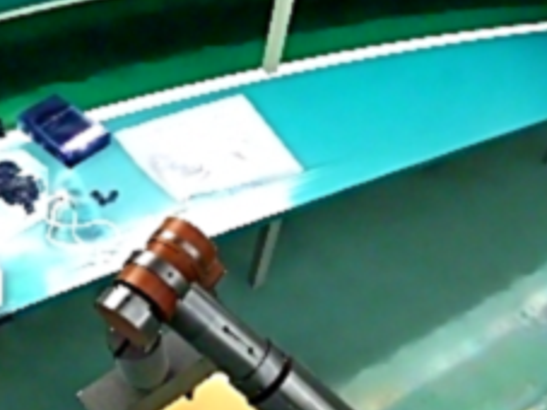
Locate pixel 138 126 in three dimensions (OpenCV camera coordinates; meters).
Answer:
(-0.288, -0.172, 1.300)

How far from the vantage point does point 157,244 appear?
19.07 inches

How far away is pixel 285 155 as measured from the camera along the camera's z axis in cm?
130.5

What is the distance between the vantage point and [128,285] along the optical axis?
18.39 inches

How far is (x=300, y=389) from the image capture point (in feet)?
1.634

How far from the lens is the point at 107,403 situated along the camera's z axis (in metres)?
0.565

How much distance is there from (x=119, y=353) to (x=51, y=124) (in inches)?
33.31

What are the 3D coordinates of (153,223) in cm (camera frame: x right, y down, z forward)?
(-22.3, 3.2, 112.3)

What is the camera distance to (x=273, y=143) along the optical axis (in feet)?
4.336

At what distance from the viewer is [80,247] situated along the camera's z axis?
106.1cm

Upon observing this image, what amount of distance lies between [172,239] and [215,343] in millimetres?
91

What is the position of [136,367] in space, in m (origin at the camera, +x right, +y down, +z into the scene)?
(-0.118, 0.139, 0.504)

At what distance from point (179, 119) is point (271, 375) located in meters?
0.920

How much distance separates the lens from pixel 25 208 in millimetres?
1098

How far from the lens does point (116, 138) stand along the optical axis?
1.282 meters
